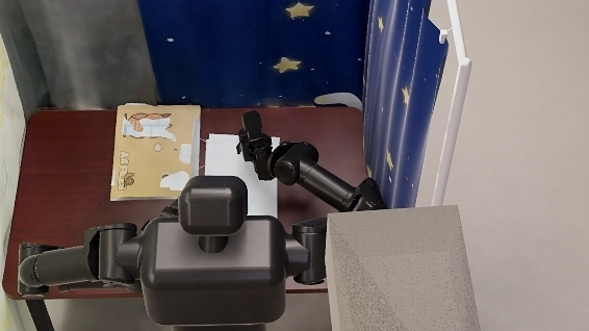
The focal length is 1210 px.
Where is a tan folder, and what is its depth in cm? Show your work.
Location: (142, 162)
Opposite edges: (114, 152), (198, 153)
Apparent size = sqrt((198 - 114)**2 + (153 - 152)**2) = 84 px
Actual size ~ 24.1 cm
Depth = focal length * actual size / apparent size = 1210 * 24.1 / 84 = 347.2 cm
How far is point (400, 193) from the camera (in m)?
2.84
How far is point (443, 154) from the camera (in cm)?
244.7
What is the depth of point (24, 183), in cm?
341.4
